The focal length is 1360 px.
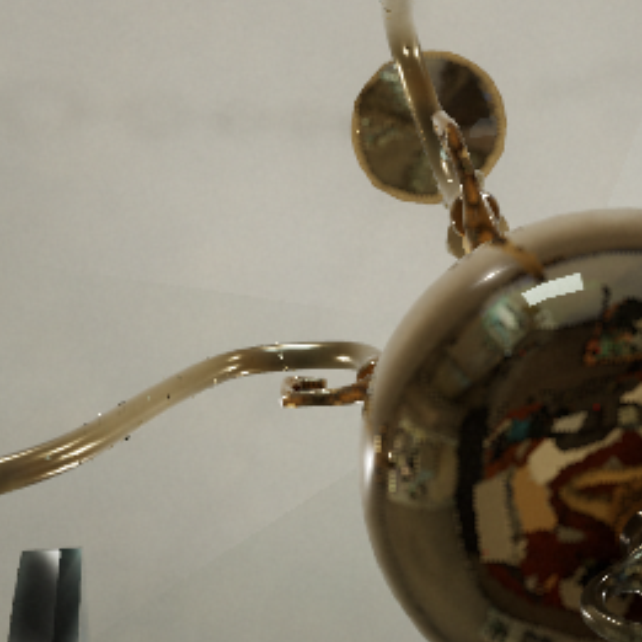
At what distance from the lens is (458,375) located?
28.8 centimetres

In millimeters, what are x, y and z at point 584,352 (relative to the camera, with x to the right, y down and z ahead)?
(52, 7, 280)

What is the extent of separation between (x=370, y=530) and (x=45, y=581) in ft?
0.578

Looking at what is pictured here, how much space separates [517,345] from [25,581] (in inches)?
6.34

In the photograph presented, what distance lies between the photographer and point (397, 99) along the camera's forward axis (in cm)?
112.1

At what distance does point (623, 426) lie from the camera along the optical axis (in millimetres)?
279

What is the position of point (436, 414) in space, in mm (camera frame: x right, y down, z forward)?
(24, 20, 290)

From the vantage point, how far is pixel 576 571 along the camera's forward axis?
0.285 m

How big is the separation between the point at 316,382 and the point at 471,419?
0.136 metres

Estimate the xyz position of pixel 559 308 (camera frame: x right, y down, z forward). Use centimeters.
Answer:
(4.8, -0.2, 28.4)

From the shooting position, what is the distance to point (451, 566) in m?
0.292

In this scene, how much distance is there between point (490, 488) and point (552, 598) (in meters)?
0.027

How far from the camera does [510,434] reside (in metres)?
0.282

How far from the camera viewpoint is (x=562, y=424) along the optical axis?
28.0 cm

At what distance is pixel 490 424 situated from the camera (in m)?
0.284

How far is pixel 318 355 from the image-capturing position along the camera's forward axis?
46.4 centimetres
